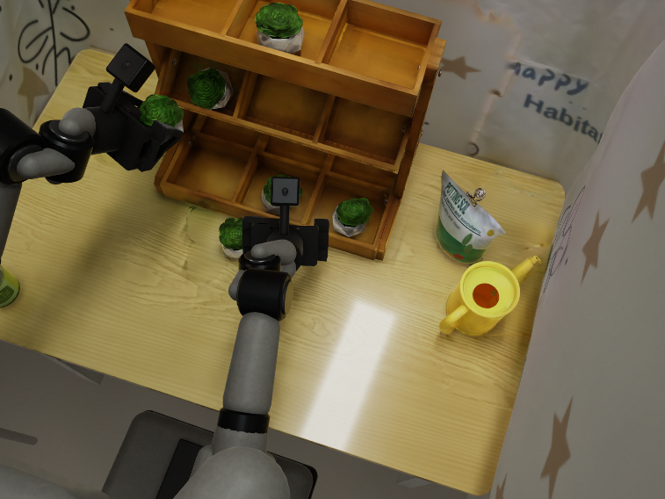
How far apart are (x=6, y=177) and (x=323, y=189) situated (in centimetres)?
62.4

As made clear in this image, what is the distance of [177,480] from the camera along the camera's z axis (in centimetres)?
149.3

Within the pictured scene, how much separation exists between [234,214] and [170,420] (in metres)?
0.68

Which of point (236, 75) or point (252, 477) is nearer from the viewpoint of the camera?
point (252, 477)

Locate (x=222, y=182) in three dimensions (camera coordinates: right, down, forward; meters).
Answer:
(-0.206, -0.126, 1.193)

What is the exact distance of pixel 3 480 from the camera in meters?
0.45

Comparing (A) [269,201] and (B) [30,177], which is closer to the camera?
(B) [30,177]

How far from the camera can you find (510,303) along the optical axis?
1.01 metres

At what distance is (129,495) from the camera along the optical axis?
4.867ft

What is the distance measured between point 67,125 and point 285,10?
0.33 meters

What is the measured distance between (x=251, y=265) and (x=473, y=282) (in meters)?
0.38

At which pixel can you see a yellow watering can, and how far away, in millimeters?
(475,296), 1125 millimeters

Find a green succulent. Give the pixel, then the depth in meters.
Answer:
[285,37], 0.842 meters

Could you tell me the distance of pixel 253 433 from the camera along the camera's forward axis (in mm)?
770

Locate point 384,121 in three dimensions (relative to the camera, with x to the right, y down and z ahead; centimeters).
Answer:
(8.3, -20.4, 101.3)

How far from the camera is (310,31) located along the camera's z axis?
899 millimetres

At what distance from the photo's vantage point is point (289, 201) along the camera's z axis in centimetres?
92.2

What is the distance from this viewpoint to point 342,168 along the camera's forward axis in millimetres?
1213

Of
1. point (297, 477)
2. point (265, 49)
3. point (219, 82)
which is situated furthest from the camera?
point (297, 477)
